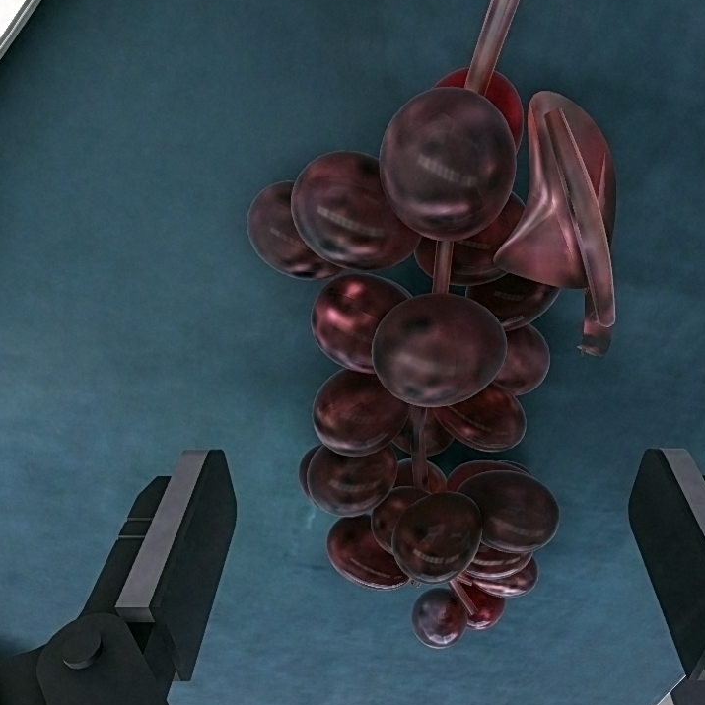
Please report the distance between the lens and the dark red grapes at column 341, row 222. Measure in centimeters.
8.6
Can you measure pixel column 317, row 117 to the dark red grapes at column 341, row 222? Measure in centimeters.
4.4
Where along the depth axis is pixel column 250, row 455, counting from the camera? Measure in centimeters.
17.2
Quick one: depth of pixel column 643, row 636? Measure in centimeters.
21.1
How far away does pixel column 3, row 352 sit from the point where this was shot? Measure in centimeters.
15.7
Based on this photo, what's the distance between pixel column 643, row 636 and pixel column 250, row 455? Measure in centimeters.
16.1
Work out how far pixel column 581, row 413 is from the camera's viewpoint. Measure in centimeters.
15.6
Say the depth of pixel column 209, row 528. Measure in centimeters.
11.5
